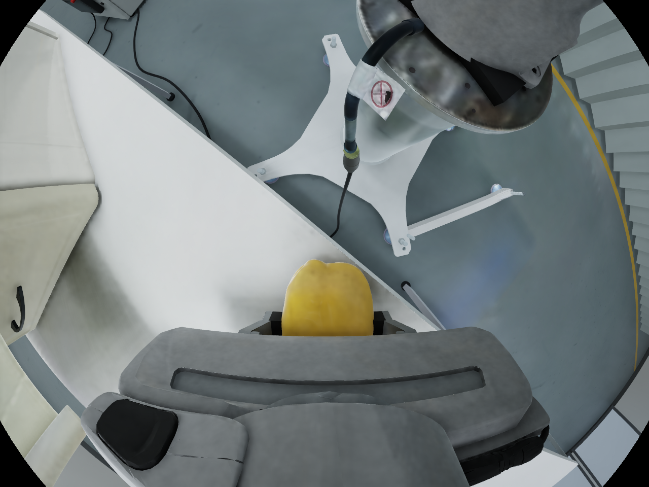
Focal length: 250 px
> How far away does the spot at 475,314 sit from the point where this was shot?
105.1 centimetres
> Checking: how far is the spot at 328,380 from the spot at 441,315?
112.3 centimetres
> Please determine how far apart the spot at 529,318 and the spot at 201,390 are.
160.2 centimetres
